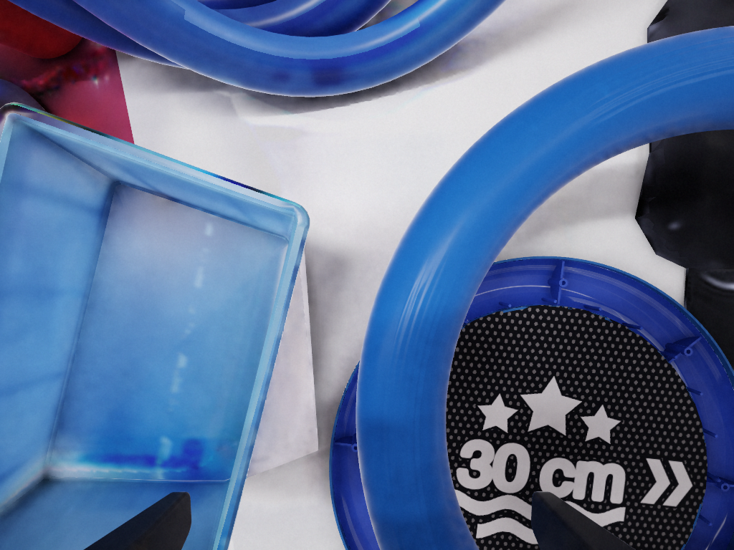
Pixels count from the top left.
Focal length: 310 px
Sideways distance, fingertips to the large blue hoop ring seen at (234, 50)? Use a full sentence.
The arm's lateral step to align the jaws with the large blue hoop ring seen at (234, 50) is 7.6 centimeters to the left.
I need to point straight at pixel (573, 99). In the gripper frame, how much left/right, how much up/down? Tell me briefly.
Shift 7.3 centimeters to the right and 11.9 centimeters up.
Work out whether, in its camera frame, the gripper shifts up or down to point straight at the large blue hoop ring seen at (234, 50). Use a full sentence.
In the wrist camera image, pointing straight at the large blue hoop ring seen at (234, 50) requires the gripper to move up.
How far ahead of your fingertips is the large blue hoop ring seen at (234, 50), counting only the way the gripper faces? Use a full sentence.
Counting only the direction the gripper points, the large blue hoop ring seen at (234, 50) is ahead of the jaw tips by 11.6 centimeters.
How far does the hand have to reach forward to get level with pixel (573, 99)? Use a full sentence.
Moving straight along its axis, the tool tip reaches the level of pixel (573, 99) after 3.9 centimeters.
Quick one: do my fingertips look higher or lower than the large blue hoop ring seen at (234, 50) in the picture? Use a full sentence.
In the picture, the fingertips appear lower than the large blue hoop ring seen at (234, 50).
